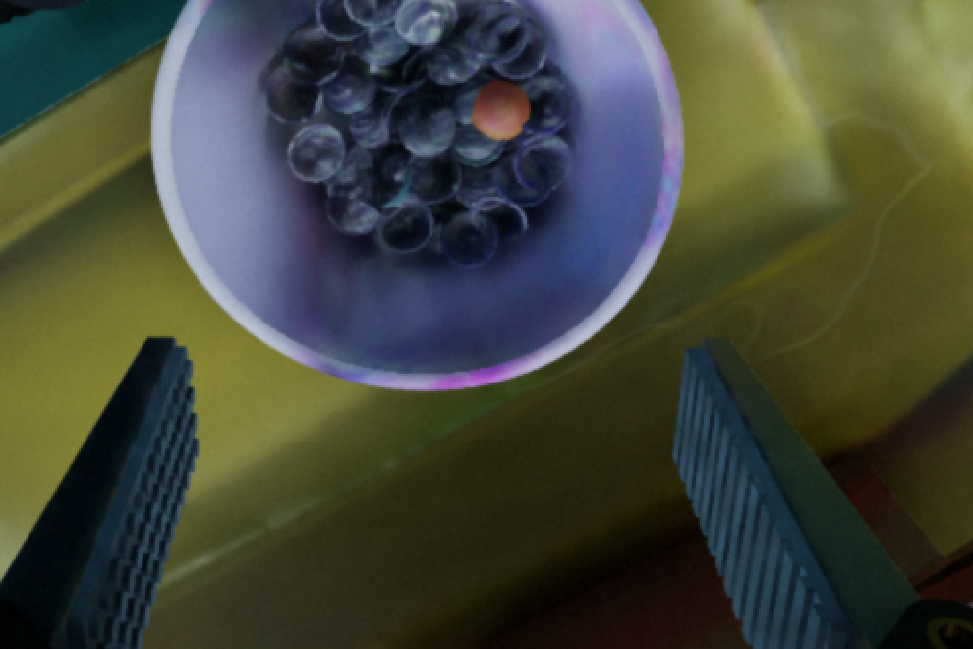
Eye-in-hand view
Between pixel x=460, y=435 and pixel x=219, y=128, my fingertips are closest to pixel x=219, y=128.
Moving straight along its axis, the tool tip reaches the level of the grey round shell located at x=427, y=10 after 10.2 cm.
In gripper coordinates, the vertical delta from the gripper's pointing axis to the grey round shell located at x=427, y=10 is 4.2 cm up.
